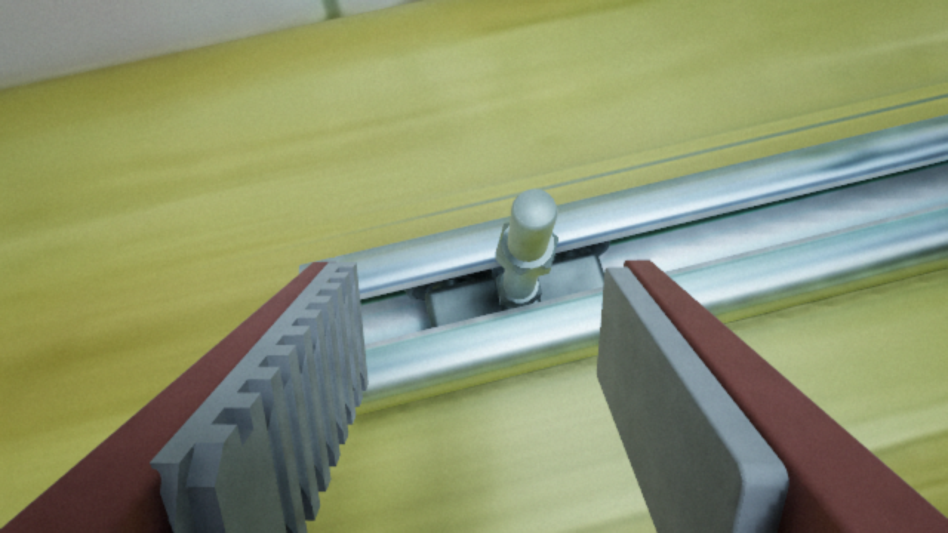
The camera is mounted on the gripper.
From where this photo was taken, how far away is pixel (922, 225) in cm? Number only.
17.1
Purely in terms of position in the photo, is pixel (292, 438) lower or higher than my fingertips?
lower
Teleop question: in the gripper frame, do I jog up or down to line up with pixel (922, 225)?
down
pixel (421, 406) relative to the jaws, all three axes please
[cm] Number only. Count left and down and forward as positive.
2.4, 8.4, 9.7
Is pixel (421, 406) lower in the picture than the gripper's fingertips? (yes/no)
yes
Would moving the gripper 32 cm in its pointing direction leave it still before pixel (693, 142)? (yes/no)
no
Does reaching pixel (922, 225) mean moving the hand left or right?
right
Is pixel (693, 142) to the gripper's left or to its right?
right
